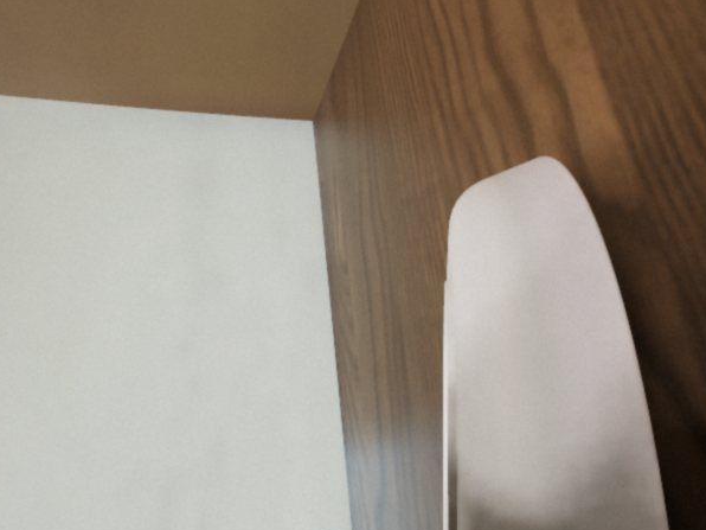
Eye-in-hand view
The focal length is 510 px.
Depth reading at pixel (323, 476) (cm)? Roughly is fine.
Answer:
Approximately 43 cm
What's the z-distance of pixel (71, 48) from the camera (cm)? Roughly is fine.
Answer:
Approximately 43 cm
Estimate the distance from the camera to pixel (40, 65). Answer in cm. Roughly is fine.
Answer:
Approximately 44 cm
Can you measure pixel (40, 65) to pixel (71, 48) (cm)? Roughly is fine.
Answer:
Approximately 4 cm
